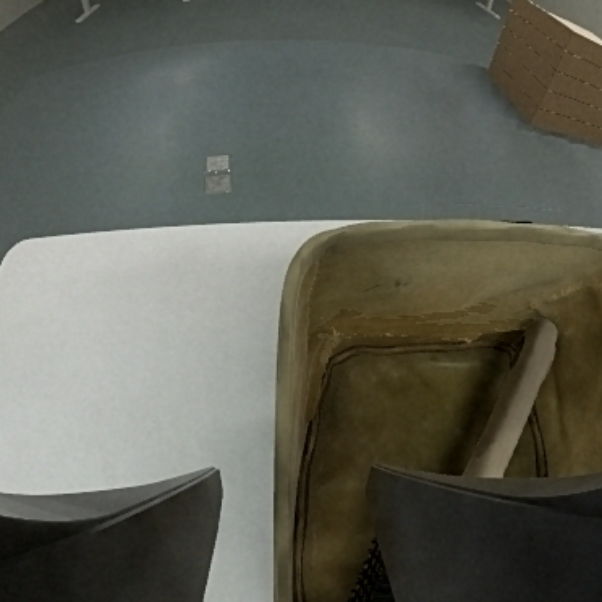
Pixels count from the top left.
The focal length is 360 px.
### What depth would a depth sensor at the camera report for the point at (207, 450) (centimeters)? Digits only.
27.0

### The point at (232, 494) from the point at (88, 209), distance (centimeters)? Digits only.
143.0

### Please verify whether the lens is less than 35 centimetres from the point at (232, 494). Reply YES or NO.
YES

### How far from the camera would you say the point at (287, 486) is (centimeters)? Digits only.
9.4

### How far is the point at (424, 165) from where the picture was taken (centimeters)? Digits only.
152.7

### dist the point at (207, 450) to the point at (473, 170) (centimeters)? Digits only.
174.7

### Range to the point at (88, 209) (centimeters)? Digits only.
128.8

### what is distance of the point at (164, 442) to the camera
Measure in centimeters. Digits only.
26.9

